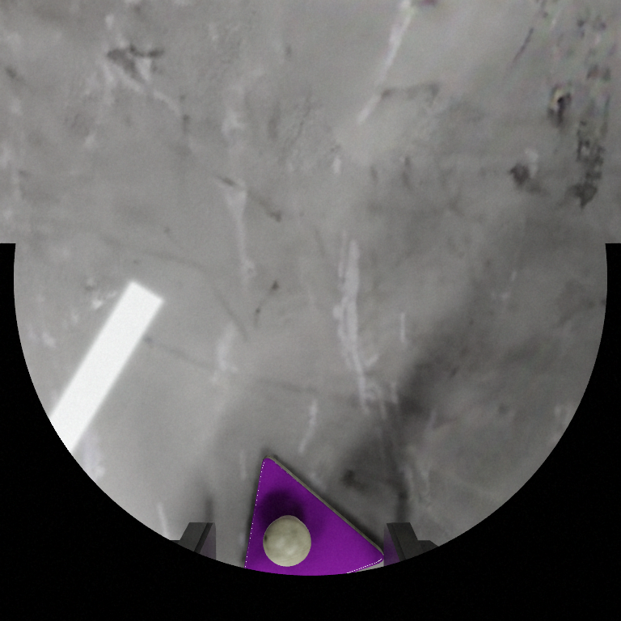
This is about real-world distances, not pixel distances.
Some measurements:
* **pixel (x=446, y=37) ↔ pixel (x=399, y=452) distance:** 12.1 cm
* **spatial distance pixel (x=350, y=213) to pixel (x=83, y=232):** 7.8 cm
* **camera range to pixel (x=84, y=391):** 17.2 cm
* **pixel (x=140, y=355) ↔ pixel (x=398, y=44) distance:** 11.7 cm
* **pixel (x=83, y=232) observed depth:** 17.0 cm
* **distance camera to pixel (x=446, y=37):** 16.8 cm
